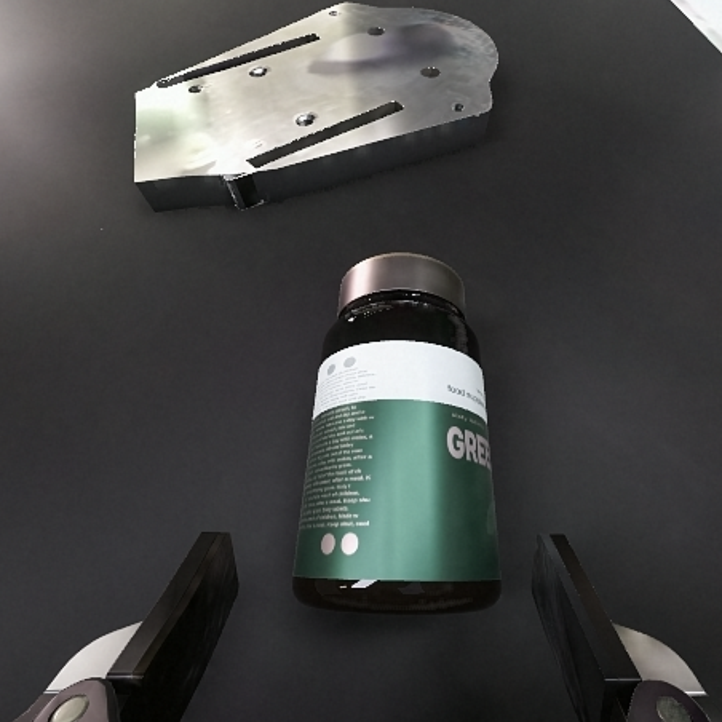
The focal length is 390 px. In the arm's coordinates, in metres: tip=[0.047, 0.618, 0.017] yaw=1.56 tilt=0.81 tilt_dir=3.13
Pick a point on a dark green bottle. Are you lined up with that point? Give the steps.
Dark green bottle: pixel (419, 398)
Going straight down, the gripper lands at: (388, 534)
Offset right in the image ≈ 0.011 m
Offset up in the image ≈ 0.034 m
Image right, in the arm's axes = (cos(yaw), sin(yaw)) = (cos(1.56), sin(1.56)) = (0.011, 1.000)
Image up, in the arm's axes = (-sin(yaw), cos(yaw)) = (-1.000, 0.011)
Move = offset right * image right + offset up * image up = 0.011 * (0.011, 1.000) + 0.034 * (-1.000, 0.011) = (-0.034, 0.011) m
Goal = tip + move = (0.047, 0.618) + (-0.034, 0.011) = (0.013, 0.629) m
Length of the move = sqrt((-0.034)^2 + 0.011^2) = 0.036 m
Lined up (within 0.02 m)? 0.036 >= 0.02, so no
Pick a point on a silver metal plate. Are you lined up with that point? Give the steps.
Silver metal plate: pixel (436, 64)
Going straight down, the gripper lands at: (388, 534)
Offset right in the image ≈ 0.029 m
Offset up in the image ≈ 0.310 m
Image right, in the arm's axes = (cos(yaw), sin(yaw)) = (cos(1.56), sin(1.56)) = (0.011, 1.000)
Image up, in the arm's axes = (-sin(yaw), cos(yaw)) = (-1.000, 0.011)
Move = offset right * image right + offset up * image up = 0.029 * (0.011, 1.000) + 0.310 * (-1.000, 0.011) = (-0.310, 0.032) m
Goal = tip + move = (0.047, 0.618) + (-0.310, 0.032) = (-0.263, 0.650) m
Length of the move = sqrt((-0.310)^2 + 0.032^2) = 0.312 m
Lined up (within 0.02 m)? 0.312 >= 0.02, so no
